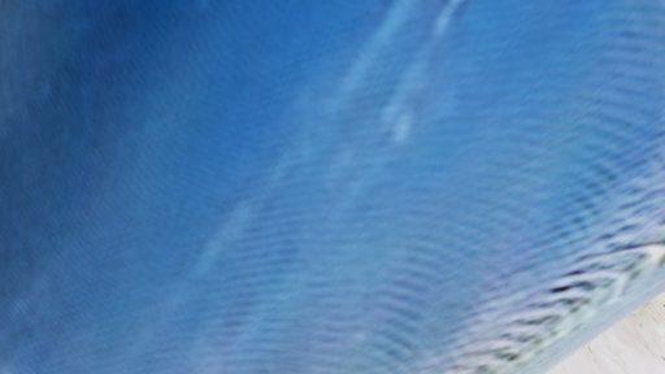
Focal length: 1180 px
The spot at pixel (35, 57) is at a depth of 291 mm.
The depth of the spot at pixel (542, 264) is 285 mm.
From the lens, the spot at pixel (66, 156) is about 288 mm away.
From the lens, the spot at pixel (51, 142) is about 290 mm away.
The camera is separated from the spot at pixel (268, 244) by 279 mm.
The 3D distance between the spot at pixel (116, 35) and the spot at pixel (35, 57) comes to 28 mm.
